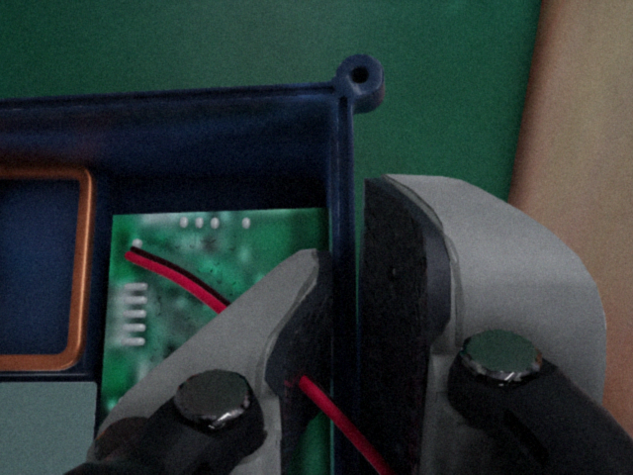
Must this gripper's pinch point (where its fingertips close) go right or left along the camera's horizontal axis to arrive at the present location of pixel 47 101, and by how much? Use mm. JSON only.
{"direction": "left", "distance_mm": 52}

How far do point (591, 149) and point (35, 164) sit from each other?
6.57 inches

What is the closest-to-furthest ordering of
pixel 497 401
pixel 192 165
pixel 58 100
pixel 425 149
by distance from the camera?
pixel 497 401 < pixel 58 100 < pixel 192 165 < pixel 425 149

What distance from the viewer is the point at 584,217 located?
0.748 ft

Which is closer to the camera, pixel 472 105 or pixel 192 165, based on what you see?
pixel 192 165

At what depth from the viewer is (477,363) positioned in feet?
0.230

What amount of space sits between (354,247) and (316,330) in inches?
0.67

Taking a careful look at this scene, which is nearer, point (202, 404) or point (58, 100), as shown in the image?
point (202, 404)

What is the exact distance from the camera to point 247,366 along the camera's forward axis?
91mm

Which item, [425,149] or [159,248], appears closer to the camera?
[159,248]

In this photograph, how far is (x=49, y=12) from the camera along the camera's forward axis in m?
0.246

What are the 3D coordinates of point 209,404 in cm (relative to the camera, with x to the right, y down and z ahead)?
(-1.1, 1.6, 7.3)

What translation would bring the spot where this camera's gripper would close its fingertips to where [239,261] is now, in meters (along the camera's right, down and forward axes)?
(-0.019, -0.001, 0.007)

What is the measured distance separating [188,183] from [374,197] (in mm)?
72

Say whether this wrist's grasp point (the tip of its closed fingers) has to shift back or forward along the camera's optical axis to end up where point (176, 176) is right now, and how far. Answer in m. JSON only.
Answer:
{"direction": "forward", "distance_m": 0.028}

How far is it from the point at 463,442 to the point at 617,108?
17.9cm

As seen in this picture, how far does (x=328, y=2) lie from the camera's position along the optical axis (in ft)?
0.875

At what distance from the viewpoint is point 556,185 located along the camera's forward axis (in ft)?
0.812

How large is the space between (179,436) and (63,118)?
0.259 ft

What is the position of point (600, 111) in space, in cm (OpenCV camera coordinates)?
(9.0, -4.0, 23.1)

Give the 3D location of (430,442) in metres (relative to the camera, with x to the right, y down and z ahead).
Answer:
(0.013, 0.023, 0.081)

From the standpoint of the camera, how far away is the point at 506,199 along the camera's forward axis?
0.280 meters

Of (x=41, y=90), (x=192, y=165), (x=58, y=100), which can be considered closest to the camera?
(x=58, y=100)

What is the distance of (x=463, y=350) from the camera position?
72mm

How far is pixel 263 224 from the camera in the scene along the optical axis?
0.451 feet

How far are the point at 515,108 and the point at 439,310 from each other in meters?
0.219

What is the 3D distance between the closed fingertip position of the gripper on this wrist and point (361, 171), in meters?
0.142
